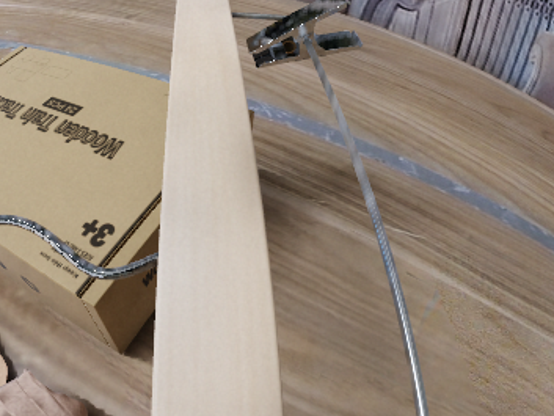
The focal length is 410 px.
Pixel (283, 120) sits 33.6 cm from the camera.
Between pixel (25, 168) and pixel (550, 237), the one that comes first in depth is pixel (25, 168).
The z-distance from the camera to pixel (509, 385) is 21.7 cm.
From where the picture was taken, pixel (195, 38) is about 16.7 cm away.
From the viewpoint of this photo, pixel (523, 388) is 21.7 cm away.
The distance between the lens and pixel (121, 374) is 19.1 cm.
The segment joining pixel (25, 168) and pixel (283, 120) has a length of 20.7 cm.
